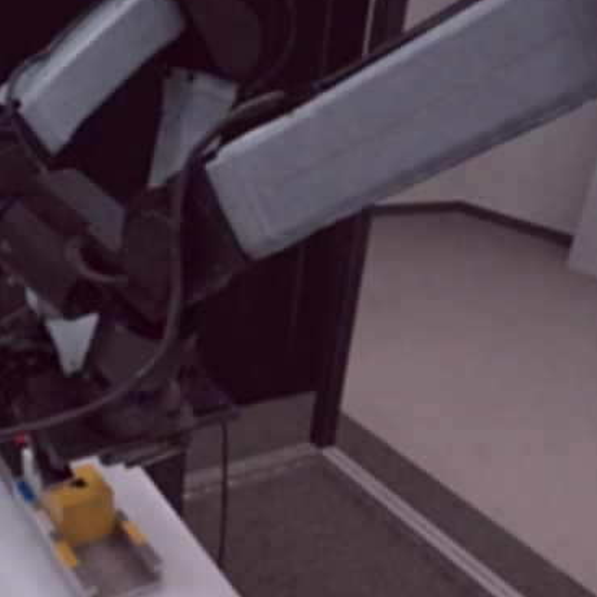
For my depth test, please say which of the spot at (466, 429) and the rail @ (101, 584) is the farther object. Answer: the spot at (466, 429)
Give me the range from the camera to the spot at (305, 253). Answer: about 2.01 m
How far from the spot at (466, 429) is the spot at (516, 424)? Answer: about 0.18 m
